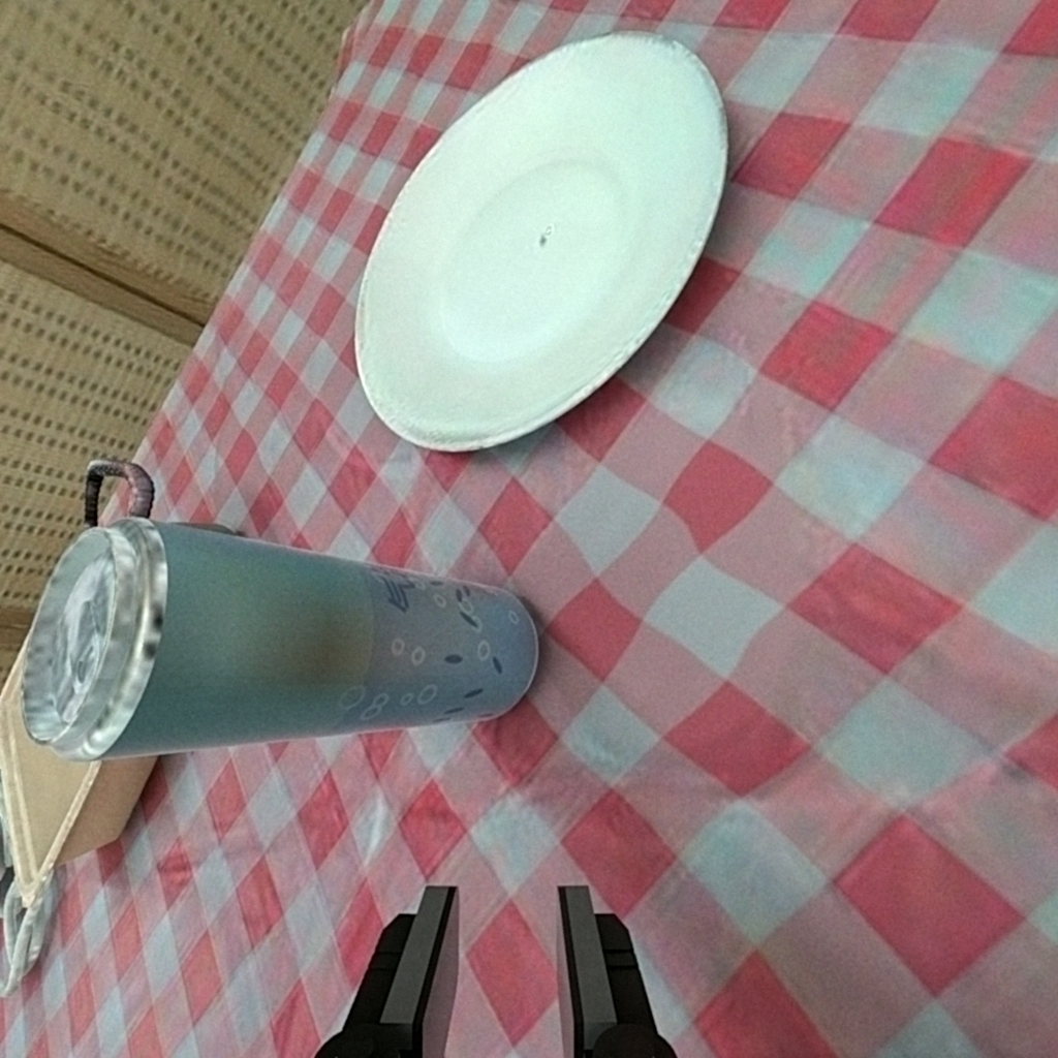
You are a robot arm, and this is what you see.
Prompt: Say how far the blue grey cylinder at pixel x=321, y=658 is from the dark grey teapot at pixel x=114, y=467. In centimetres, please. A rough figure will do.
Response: ~27 cm.

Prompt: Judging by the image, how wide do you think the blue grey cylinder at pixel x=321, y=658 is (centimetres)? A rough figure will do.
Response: ~5 cm.

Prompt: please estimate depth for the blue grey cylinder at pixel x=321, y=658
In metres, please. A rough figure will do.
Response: ~0.14 m.

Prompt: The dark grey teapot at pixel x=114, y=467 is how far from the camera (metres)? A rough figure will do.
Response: ~0.32 m.

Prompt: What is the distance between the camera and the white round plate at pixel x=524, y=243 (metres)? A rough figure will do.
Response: ~0.28 m.

